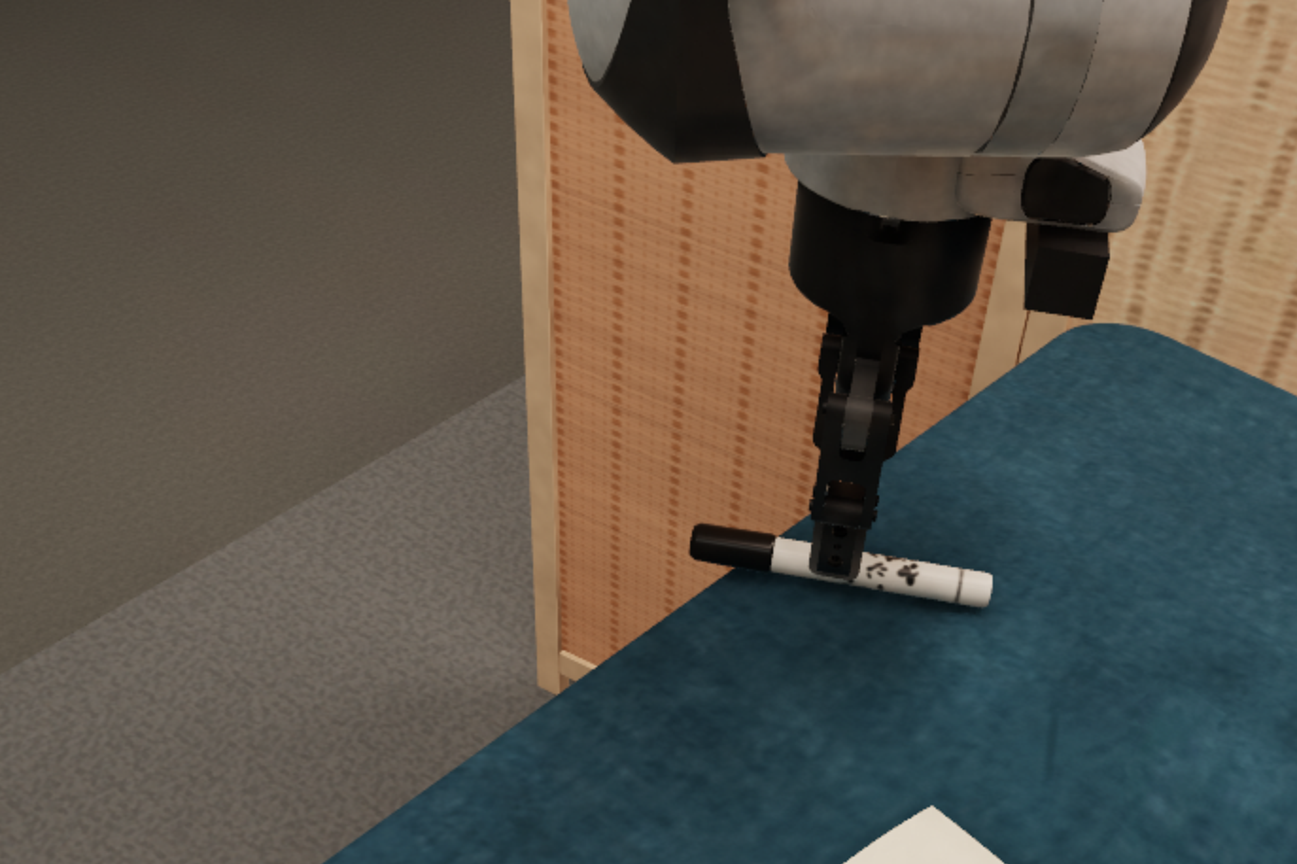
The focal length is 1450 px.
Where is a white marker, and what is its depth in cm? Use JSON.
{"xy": [927, 583], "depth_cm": 66.7}
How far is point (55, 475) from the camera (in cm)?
179.1
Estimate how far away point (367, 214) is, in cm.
232.1
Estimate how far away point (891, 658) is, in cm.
64.8
